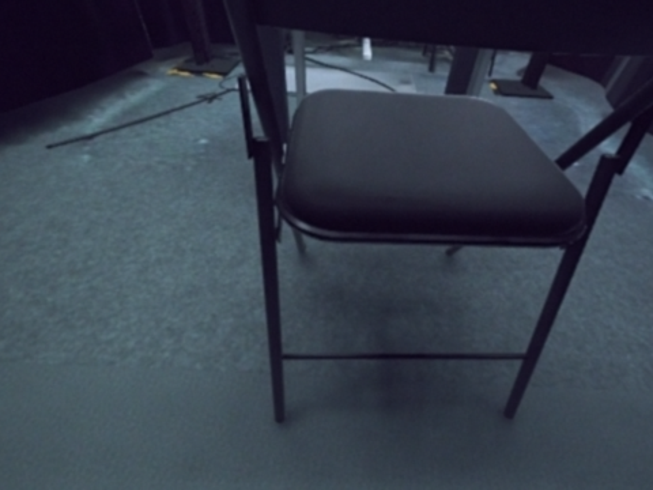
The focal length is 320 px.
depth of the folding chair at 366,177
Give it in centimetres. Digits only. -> 36.2
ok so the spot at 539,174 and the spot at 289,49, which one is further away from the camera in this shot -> spot at 289,49
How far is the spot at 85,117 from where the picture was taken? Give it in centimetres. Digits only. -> 143.5
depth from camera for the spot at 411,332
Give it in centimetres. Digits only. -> 68.3
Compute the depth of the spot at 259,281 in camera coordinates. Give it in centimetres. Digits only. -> 79.1
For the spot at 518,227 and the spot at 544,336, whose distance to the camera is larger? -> spot at 544,336
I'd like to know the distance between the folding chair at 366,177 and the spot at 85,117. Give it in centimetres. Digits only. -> 157.1
